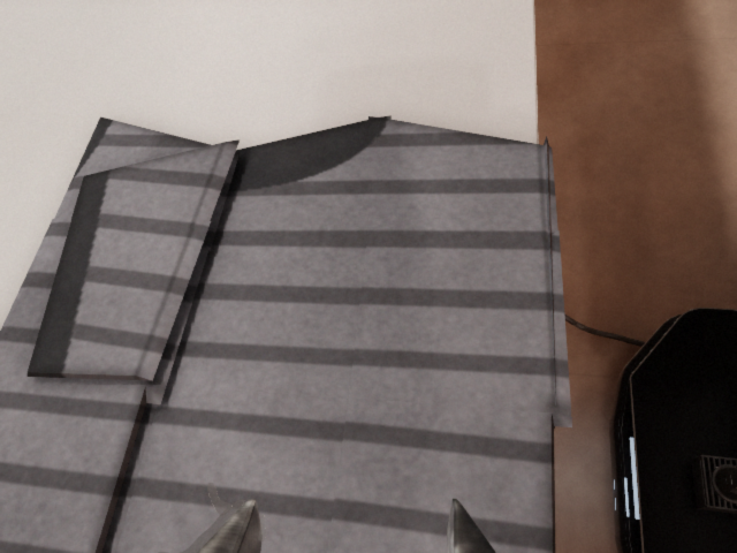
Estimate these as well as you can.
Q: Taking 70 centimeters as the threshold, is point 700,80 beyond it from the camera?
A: Yes.
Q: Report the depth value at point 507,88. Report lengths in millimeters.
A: 260 millimeters.
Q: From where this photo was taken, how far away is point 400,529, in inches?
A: 7.0 inches.
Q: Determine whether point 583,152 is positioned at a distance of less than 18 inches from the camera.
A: No.
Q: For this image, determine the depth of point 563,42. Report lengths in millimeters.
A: 1273 millimeters.
